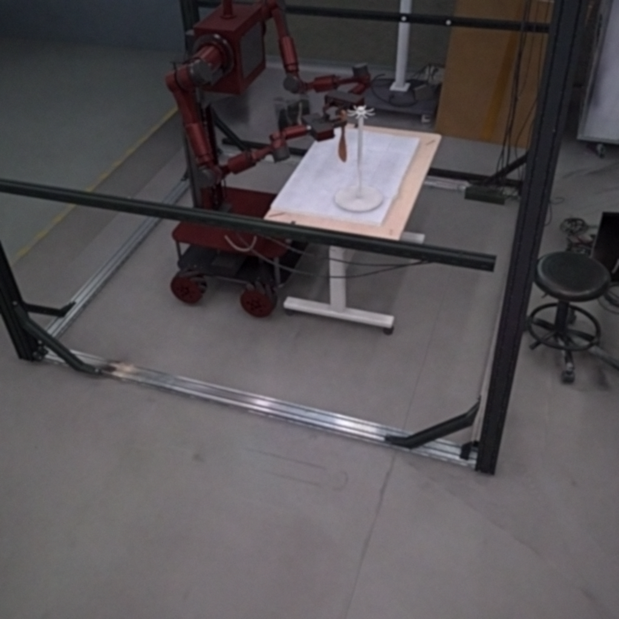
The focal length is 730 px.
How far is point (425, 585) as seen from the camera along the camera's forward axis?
249.7cm

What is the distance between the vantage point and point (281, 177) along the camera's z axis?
15.329 ft

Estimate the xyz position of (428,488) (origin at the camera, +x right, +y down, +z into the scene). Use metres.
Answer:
(0.460, 0.688, 2.801)

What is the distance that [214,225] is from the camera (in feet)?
8.16

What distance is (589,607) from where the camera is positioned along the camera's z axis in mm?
2413

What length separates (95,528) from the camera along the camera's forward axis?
2.73 meters

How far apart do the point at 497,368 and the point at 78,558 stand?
5.386 ft

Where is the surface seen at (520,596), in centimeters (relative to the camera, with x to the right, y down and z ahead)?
(71.1, 96.8, 245.2)

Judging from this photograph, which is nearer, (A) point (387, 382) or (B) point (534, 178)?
(B) point (534, 178)

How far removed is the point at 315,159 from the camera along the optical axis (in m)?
3.49

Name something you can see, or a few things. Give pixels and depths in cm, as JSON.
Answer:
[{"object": "white hook stand", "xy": [373, 199], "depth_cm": 317.9}, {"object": "black stool", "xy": [562, 270], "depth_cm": 307.6}]

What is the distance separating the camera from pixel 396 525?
2.68 m

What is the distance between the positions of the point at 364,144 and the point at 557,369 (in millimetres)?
1414

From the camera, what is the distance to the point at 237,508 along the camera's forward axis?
2.77 m

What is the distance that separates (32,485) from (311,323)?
56.80 inches

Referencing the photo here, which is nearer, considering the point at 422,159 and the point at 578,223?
the point at 422,159

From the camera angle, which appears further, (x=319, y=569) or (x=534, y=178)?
(x=319, y=569)

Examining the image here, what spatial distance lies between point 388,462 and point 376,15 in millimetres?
2470
